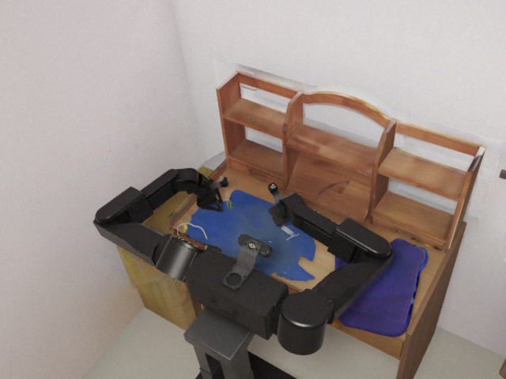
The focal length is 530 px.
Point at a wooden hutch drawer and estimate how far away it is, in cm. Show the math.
Position in the image: (432, 242)
Edge pixels: (372, 219), (442, 247)
Apparent size = √((442 - 372)² + (247 - 219)²) = 75 px
Actual size ≈ 26.2 cm
Distance from the camera = focal length × actual size / apparent size = 530 × 26.2 / 75 = 185.1 cm
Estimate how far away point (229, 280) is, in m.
1.397
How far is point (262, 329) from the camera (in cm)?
136.5
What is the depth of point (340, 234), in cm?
158.1
